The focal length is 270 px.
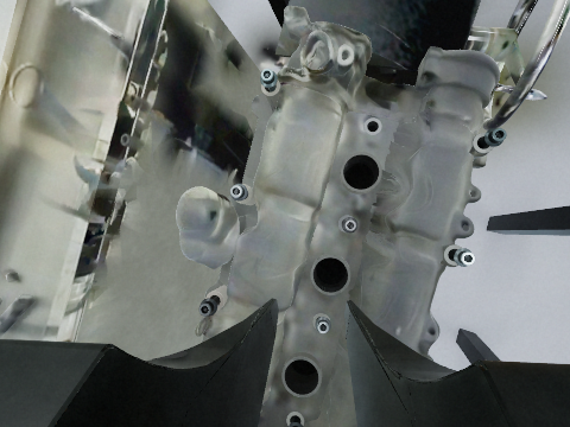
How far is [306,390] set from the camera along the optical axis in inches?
8.12

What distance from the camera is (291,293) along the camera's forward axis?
203 mm

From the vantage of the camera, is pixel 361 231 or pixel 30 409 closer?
pixel 30 409

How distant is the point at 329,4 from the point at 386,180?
259mm

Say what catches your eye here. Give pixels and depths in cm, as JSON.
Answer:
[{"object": "dark grey bolt", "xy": [493, 138], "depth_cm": 15.9}]

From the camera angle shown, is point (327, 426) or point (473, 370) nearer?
point (473, 370)

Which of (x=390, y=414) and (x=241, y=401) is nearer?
(x=390, y=414)

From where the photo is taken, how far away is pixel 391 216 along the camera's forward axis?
181 mm

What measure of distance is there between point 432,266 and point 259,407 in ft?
0.448

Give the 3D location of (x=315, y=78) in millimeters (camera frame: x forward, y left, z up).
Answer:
(179, -22, 91)

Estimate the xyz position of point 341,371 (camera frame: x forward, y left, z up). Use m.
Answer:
(0.191, -0.042, -0.116)

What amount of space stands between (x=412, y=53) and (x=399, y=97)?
11.8 cm

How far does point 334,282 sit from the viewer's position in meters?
0.230

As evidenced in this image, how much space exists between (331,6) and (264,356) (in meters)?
0.376

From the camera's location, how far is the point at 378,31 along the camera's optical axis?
292 mm

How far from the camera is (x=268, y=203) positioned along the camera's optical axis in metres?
0.196

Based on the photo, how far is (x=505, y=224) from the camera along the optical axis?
0.768 meters

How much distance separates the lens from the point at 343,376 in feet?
0.614
